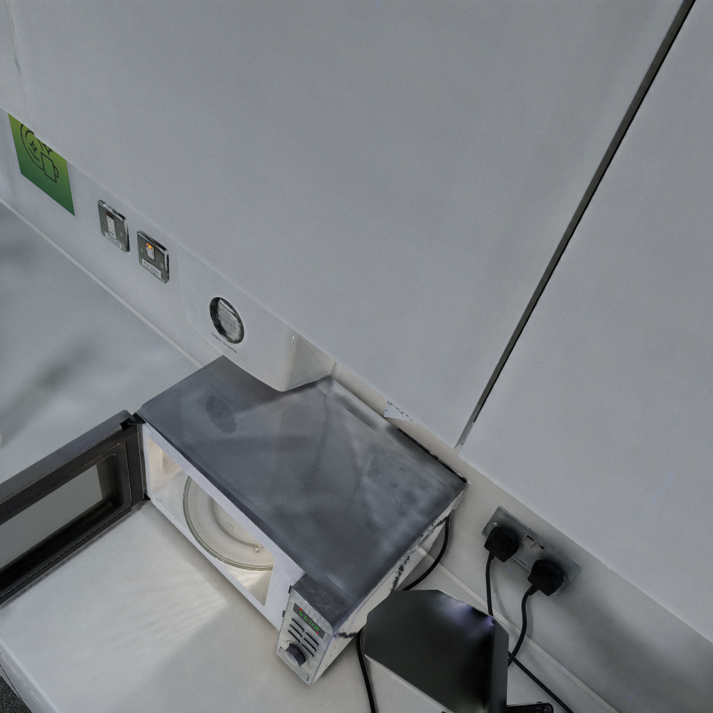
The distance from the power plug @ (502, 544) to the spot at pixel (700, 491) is 61 cm.
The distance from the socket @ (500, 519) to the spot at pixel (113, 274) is 97 cm.
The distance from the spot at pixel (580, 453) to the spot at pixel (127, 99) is 49 cm.
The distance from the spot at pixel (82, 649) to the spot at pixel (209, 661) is 19 cm.
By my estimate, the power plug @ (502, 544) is 99 cm from the camera.
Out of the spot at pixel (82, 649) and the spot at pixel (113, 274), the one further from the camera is the spot at pixel (113, 274).
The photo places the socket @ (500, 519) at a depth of 100 cm.
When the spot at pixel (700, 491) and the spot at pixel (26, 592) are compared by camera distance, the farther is the spot at pixel (26, 592).
